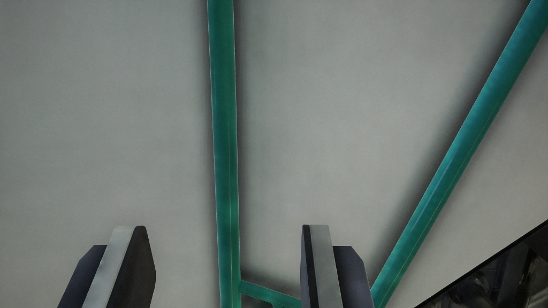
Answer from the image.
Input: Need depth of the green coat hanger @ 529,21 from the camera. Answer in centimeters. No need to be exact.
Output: About 13 cm from the camera.
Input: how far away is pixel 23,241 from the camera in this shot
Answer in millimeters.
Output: Close to 164 mm.
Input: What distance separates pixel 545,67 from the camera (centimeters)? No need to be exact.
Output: 15 cm.
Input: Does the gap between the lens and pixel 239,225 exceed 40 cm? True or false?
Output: false
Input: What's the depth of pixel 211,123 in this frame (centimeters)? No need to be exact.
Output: It's 15 cm away.
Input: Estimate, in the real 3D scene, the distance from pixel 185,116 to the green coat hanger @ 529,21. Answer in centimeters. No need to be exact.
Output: Around 12 cm, point to point.
